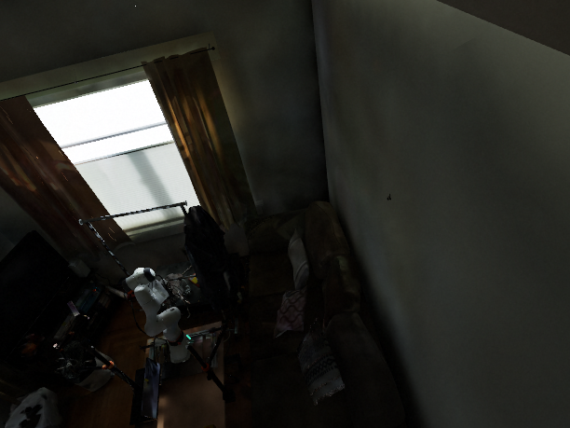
Input: Distance of the grey pillow at column 293, row 247 from the lens? Report lengths in meters.
Output: About 3.21 m
Input: What is the depth value of the surface at column 208, row 410? Report lengths in meters.
Output: About 2.14 m
Input: Are the camera and the clothes rack at column 87, row 221 separated by more than 5 m?
Output: No
Input: How far away does the surface at column 29, row 386 sit from the point where this was shot? Report lengths in meters.
Output: About 3.15 m
Input: Range to the black draped fabric at column 202, row 231? Report lengths in meters.
Output: About 2.47 m
Input: Work out how far the surface at column 14, row 205 is from the camera's viewpoint. Report lengths in meters.
Output: About 3.16 m
Input: Tell me whether the surface at column 303, row 220 is closer to the camera than the patterned pillow at column 291, row 312.
Output: No
Input: Is the surface at column 363, row 347 or is the surface at column 332, row 127 the farther one from the camera?
Output: The surface at column 332, row 127
